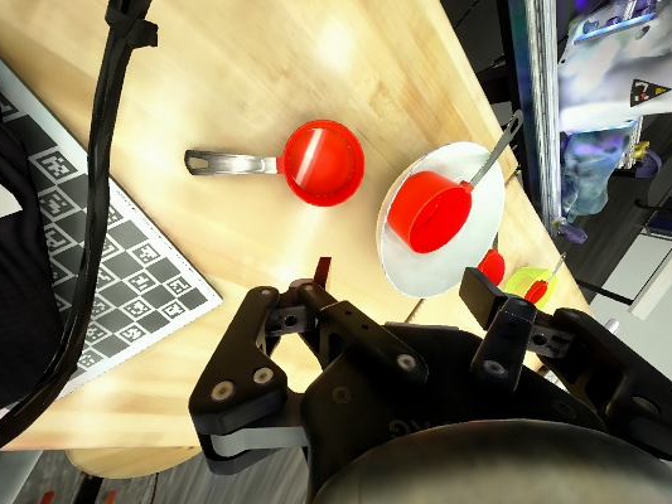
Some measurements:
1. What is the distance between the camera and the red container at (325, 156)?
0.241 m
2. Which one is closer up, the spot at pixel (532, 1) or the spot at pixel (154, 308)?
the spot at pixel (154, 308)
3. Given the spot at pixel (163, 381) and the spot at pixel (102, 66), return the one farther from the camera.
the spot at pixel (163, 381)
